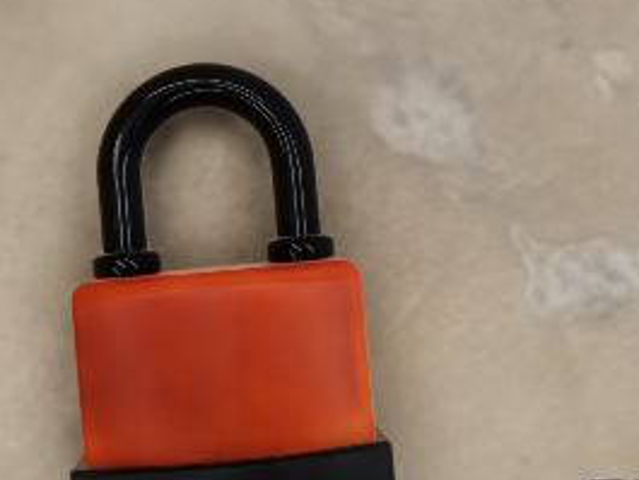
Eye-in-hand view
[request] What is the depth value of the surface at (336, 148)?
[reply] Around 16.1cm
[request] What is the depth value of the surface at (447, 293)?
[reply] Around 16.5cm
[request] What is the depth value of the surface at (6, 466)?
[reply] Around 16.1cm
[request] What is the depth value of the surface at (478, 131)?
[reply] Around 16.3cm
